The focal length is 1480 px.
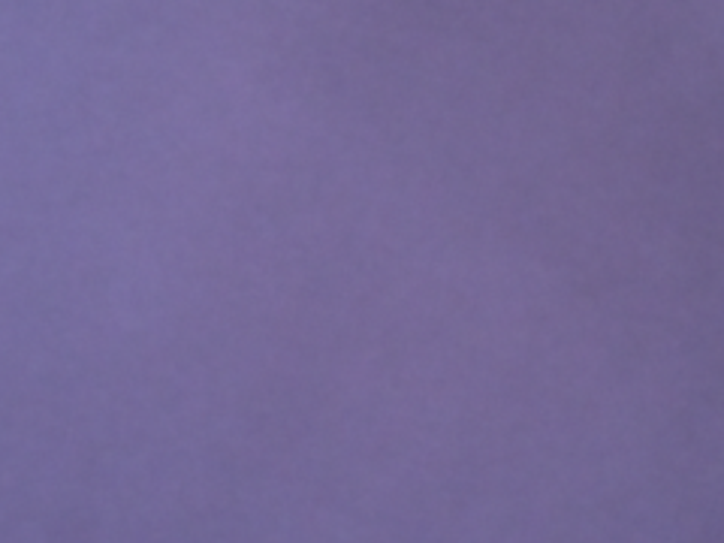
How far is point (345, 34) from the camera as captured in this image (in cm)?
11.6

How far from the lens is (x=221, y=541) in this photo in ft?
0.422

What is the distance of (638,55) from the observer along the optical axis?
114 mm

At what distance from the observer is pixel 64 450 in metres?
0.128

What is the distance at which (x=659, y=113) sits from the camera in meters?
0.115

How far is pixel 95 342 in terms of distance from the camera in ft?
0.410

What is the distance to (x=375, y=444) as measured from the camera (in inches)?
4.92

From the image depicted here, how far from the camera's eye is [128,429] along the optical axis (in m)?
0.127
